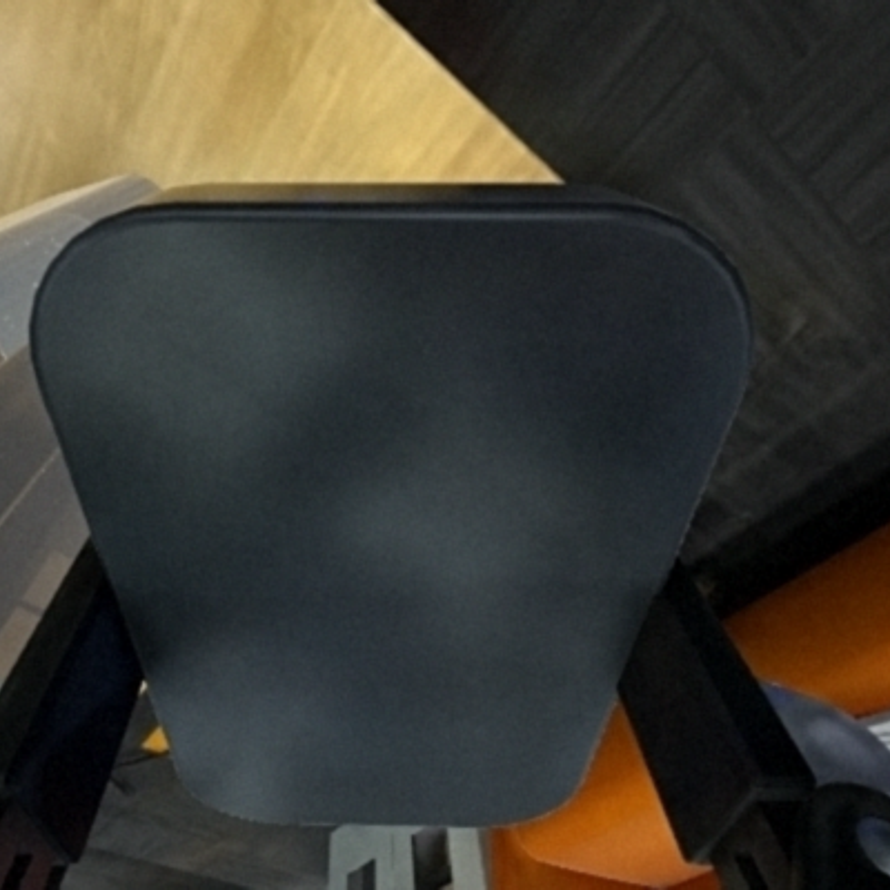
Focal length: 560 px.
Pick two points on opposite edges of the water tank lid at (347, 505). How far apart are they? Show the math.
Physical size ≈ 7.6 cm
Edges: (80, 505), (698, 505)
Size in the image = 698 - 80 = 618 px
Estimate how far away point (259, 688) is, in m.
0.089
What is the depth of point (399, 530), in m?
0.071
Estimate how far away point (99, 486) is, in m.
0.068
